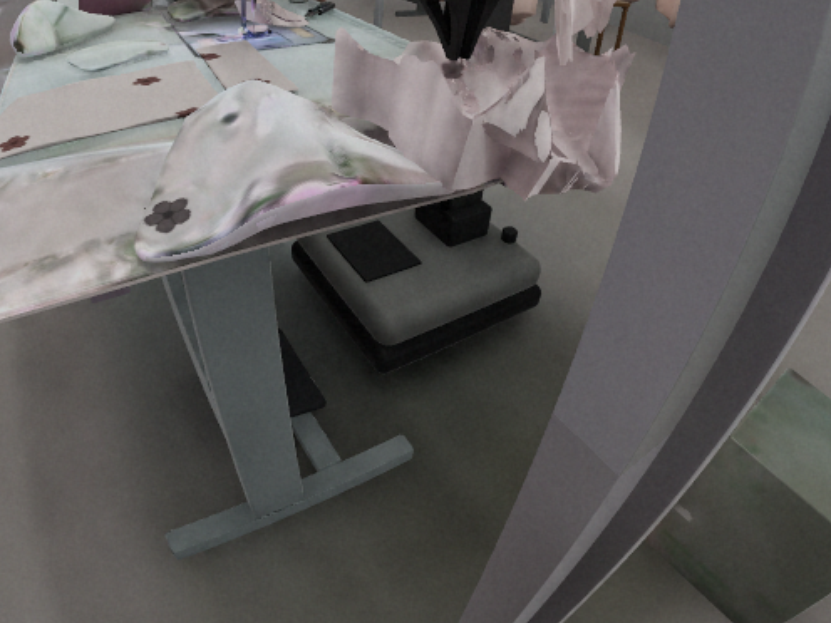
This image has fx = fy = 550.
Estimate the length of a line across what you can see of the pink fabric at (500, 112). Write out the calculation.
Real size: about 21.9 cm
Edges: (332, 95), (621, 125)
Apparent size = sqrt((621 - 332)^2 + (125 - 95)^2) = 291 px
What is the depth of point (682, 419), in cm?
21.2
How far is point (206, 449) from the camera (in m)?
0.982
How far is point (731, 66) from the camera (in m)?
0.125
